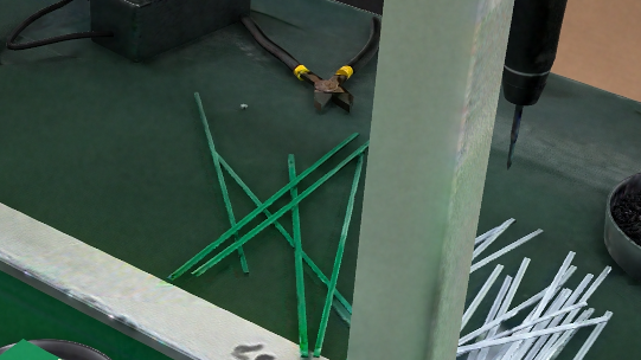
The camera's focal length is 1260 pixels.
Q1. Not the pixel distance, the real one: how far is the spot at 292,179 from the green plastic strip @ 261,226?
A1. about 6.6 centimeters

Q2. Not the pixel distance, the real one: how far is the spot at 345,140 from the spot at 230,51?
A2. about 15.8 centimeters

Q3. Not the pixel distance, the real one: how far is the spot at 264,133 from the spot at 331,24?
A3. about 18.8 centimeters

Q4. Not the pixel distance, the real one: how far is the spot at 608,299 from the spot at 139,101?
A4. about 36.0 centimeters

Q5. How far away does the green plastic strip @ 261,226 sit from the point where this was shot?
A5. about 75.5 centimeters

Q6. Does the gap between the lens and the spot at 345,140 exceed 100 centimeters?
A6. no

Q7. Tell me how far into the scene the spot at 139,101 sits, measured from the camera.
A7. about 89.2 centimeters

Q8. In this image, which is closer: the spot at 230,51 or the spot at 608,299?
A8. the spot at 608,299

